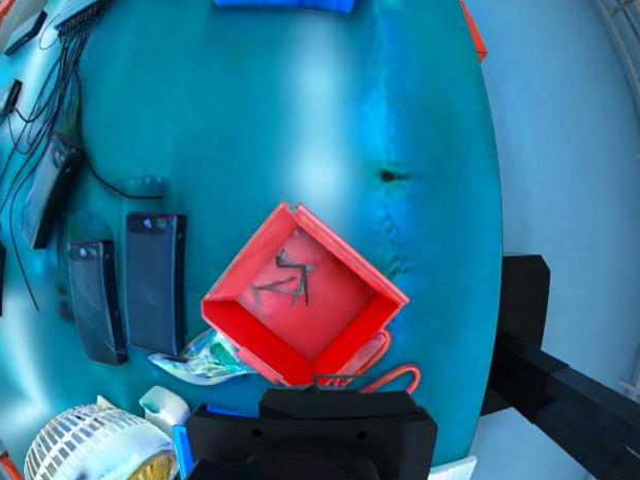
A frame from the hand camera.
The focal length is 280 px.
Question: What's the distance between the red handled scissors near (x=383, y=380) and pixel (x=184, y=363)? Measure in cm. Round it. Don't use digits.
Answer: Twenty-two centimetres

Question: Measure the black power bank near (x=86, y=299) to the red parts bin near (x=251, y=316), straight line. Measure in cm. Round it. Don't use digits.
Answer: Twenty-one centimetres

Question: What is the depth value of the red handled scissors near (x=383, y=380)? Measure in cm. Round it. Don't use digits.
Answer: Twenty-seven centimetres

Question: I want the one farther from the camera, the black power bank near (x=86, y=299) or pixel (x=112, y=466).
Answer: The black power bank near (x=86, y=299)

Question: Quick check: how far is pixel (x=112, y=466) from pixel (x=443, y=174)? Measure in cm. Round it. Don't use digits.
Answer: Forty-three centimetres

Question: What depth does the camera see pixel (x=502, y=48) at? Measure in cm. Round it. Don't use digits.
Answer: Ninety-eight centimetres

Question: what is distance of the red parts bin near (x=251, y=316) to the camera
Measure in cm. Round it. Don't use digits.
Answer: Twenty-six centimetres

